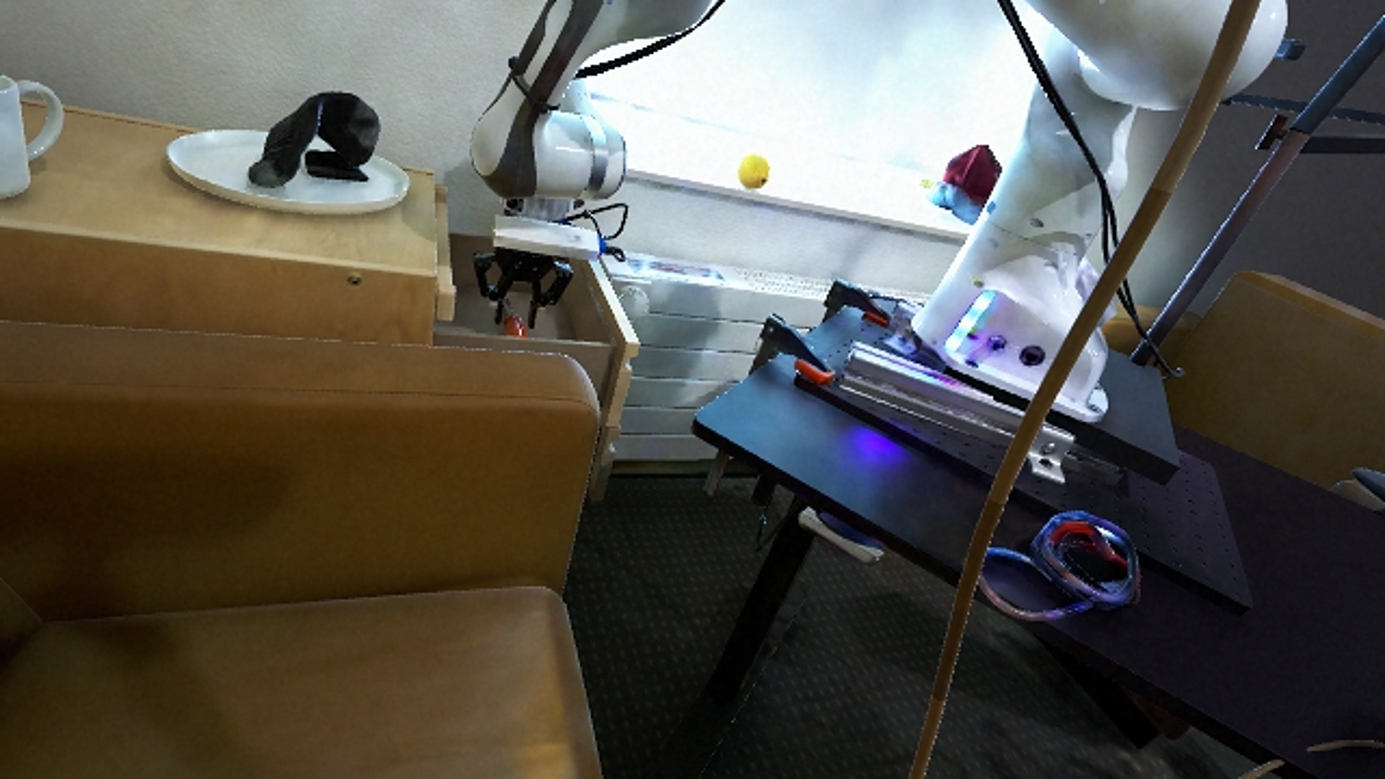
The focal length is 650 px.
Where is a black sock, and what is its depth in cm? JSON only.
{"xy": [280, 159], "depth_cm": 76.3}
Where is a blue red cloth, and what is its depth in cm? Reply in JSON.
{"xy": [957, 206], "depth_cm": 169.4}
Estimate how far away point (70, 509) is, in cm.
55.0
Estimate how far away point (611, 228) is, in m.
1.277
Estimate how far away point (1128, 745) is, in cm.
136.7
